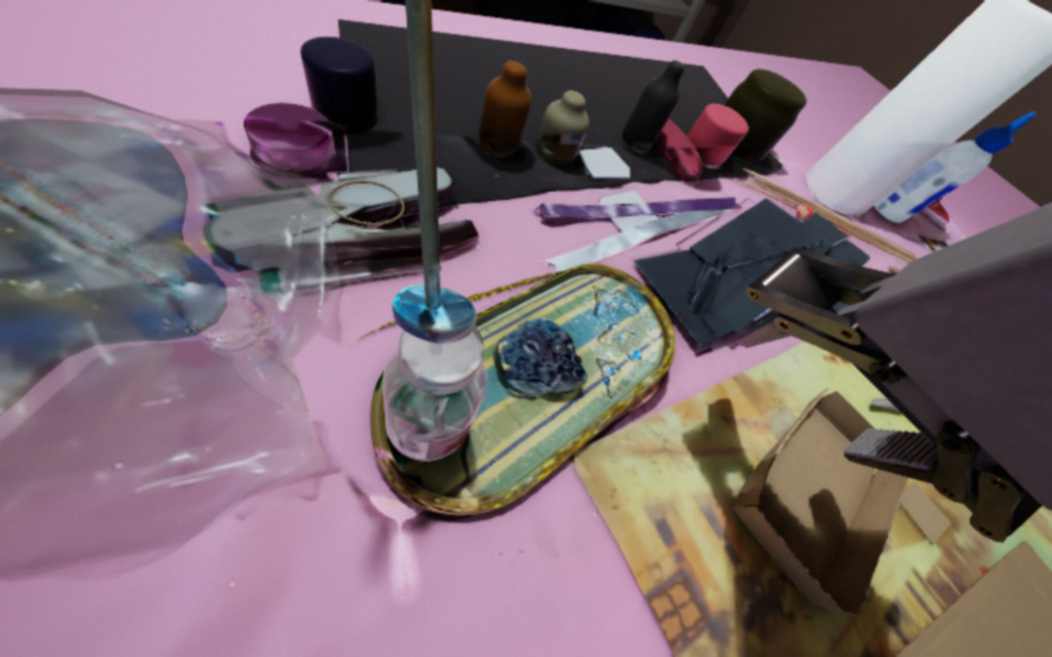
<question>What gripper opening do I need for the dark blue ornament seen at column 532, row 370 in m?</question>
<answer>0.056 m</answer>
<question>The purple ribbon strip seen at column 577, row 212 — depth in m?</question>
<answer>0.370 m</answer>
<question>What's the camera depth reading for the small clear bottle seen at column 434, row 394 in m?</question>
<answer>0.154 m</answer>
<question>What's the distance to the dark blue ornament seen at column 532, row 370 from the camera position in m?</question>
<answer>0.252 m</answer>
<question>How far is the white cylinder from where the picture was taken in m?</question>
<answer>0.448 m</answer>
